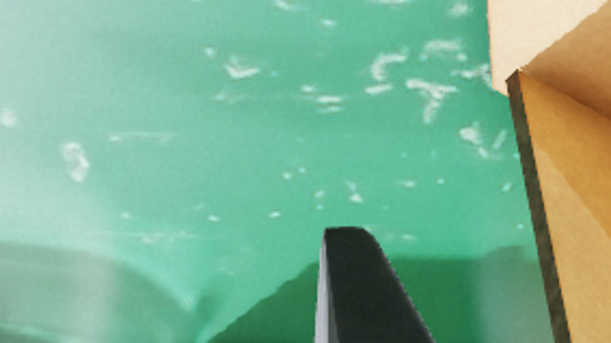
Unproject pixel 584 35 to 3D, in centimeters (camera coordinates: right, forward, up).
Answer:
(4.2, 21.4, 2.1)

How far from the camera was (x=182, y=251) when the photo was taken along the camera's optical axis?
253 millimetres

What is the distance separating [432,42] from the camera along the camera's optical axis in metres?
0.219

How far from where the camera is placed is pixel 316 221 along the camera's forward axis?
24.8cm

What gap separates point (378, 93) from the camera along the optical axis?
226 millimetres

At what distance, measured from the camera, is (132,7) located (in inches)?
8.34

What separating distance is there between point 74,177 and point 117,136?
1.3cm

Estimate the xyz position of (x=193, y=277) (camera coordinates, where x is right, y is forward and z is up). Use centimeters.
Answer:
(-2.1, 25.8, -2.0)

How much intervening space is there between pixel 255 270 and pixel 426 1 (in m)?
0.069

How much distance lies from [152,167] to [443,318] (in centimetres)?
6.8

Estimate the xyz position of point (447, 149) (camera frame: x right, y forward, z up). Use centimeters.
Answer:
(2.4, 23.6, 0.4)

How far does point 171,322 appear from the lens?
0.268 m

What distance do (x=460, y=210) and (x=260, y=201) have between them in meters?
0.035

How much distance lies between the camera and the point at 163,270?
257 mm

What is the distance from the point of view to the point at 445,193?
24.4 cm

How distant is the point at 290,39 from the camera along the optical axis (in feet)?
0.714

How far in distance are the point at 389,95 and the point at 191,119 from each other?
1.29 inches
